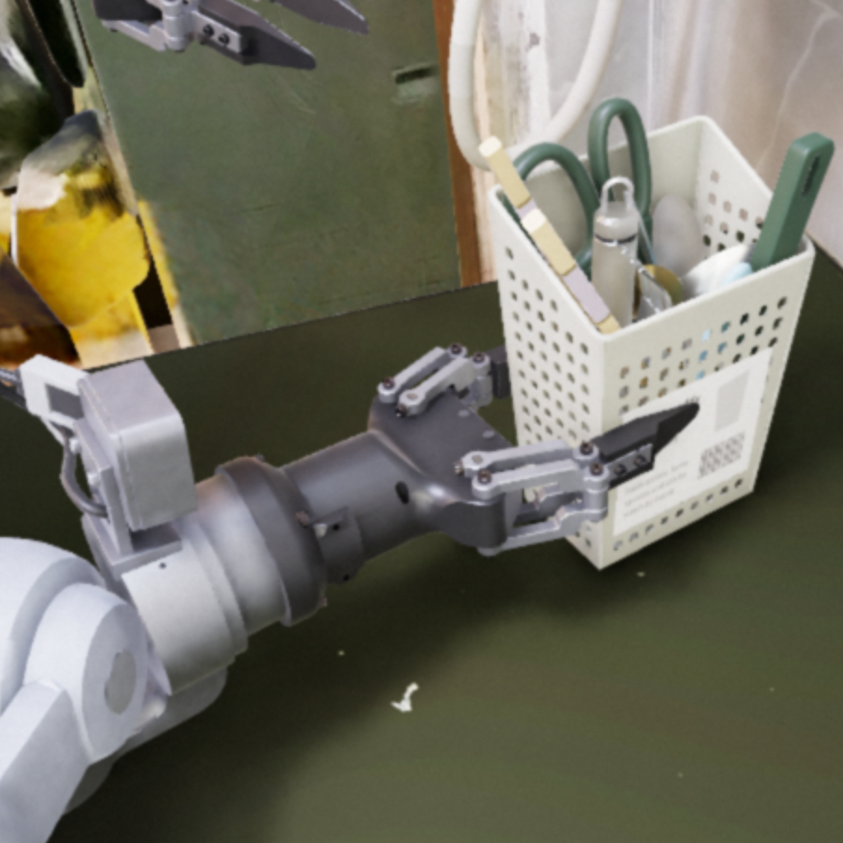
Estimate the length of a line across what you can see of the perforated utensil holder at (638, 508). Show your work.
Actual size ≈ 12.6 cm
Edge pixels: (509, 371), (773, 413)
Size in pixels = √((773 − 509)² + (413 − 371)²) = 267 px
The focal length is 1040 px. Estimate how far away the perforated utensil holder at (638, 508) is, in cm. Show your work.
Depth = focal length × actual size / size in pixels = 1040 × 12.6 / 267 = 49.1 cm
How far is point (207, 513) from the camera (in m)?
0.382
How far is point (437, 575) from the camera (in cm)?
50.6
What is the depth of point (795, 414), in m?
0.564
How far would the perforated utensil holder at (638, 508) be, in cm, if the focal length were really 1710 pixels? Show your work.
Depth = focal length × actual size / size in pixels = 1710 × 12.6 / 267 = 80.7 cm
